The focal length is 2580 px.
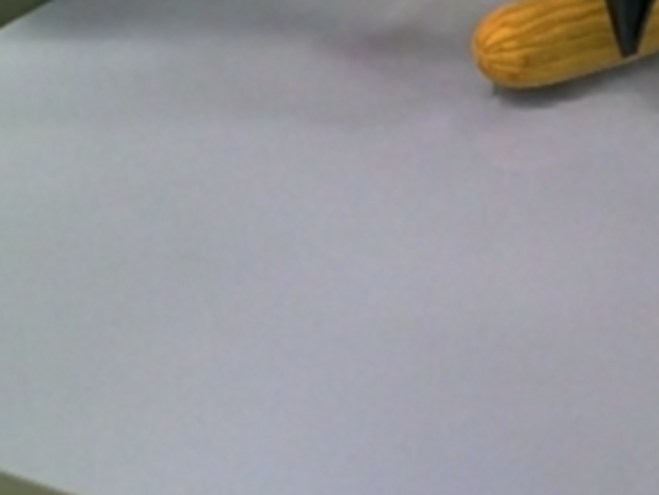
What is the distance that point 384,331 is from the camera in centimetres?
129.8

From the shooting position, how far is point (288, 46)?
1620 mm

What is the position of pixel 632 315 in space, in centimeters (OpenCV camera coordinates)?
(15.3, 3.5, 129.9)

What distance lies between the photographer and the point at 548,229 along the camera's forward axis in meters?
1.386

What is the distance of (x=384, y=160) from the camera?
4.824ft

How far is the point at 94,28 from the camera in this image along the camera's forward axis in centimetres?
166.0

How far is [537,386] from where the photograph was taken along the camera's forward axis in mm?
1243

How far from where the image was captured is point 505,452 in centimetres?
119.3

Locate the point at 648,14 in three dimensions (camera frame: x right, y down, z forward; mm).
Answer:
(188, -137, 1512)

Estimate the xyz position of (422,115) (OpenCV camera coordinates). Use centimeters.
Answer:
(5.5, -7.8, 152.2)

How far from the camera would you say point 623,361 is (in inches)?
49.59

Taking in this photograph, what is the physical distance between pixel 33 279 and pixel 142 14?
0.354 meters

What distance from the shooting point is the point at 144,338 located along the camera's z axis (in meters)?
1.304

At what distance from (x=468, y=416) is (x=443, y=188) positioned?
0.242 metres
